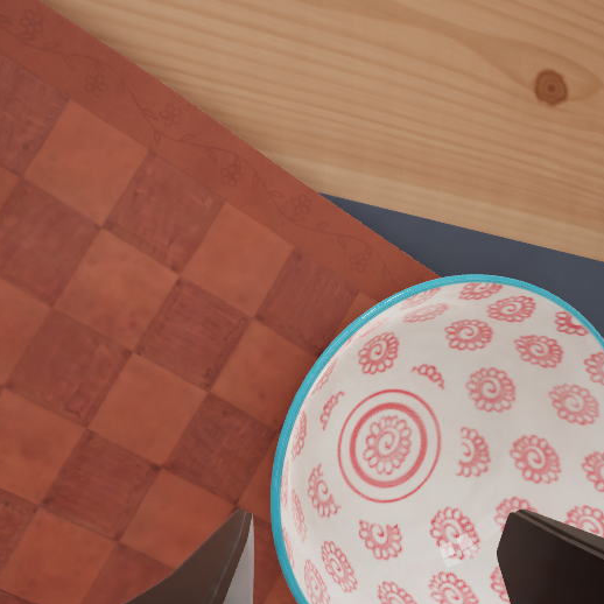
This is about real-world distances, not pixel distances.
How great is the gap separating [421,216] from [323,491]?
0.351 feet

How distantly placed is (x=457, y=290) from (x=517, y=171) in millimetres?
94

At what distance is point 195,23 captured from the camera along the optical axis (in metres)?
0.223

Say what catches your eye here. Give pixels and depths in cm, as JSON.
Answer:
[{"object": "white bowl", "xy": [373, 555], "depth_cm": 22.8}]

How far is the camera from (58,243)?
0.210 metres

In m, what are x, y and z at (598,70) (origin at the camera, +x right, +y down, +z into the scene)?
(0.118, -0.092, 0.273)

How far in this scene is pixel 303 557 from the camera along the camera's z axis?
7.59 inches

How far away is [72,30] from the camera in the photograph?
0.207 metres

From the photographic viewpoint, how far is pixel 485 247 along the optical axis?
0.261 m

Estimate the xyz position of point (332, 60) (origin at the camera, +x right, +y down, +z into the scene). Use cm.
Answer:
(1.1, -8.5, 23.8)

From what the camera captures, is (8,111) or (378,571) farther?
(378,571)

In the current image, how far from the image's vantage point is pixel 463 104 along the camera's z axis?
25.5 centimetres

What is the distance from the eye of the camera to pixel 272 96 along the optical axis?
233 mm

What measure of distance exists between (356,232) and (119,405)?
10.2cm

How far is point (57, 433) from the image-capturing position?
214mm

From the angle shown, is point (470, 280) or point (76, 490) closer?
point (470, 280)

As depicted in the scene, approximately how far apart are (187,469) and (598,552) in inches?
6.68

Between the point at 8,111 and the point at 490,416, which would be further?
the point at 490,416
